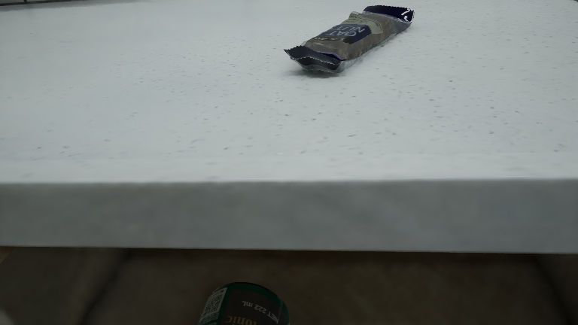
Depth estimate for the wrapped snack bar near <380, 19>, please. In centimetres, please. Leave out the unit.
36.6
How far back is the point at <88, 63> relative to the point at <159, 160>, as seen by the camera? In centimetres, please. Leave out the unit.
17.5
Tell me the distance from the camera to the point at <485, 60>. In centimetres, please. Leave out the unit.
30.5
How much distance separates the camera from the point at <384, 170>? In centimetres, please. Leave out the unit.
18.5
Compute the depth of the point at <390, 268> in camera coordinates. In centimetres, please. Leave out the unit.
37.1
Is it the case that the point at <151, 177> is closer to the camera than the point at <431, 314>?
Yes.
